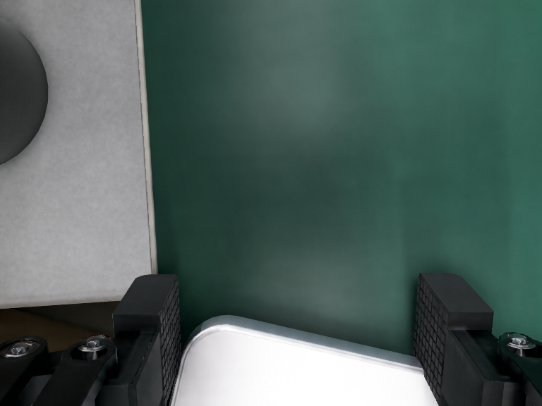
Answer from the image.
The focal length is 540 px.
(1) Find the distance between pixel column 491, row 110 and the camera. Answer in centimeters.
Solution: About 10.8 centimeters
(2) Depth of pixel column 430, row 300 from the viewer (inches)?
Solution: About 3.9 inches
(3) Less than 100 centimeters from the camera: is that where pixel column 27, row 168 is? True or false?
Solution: True
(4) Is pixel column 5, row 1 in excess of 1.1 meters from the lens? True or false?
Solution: False
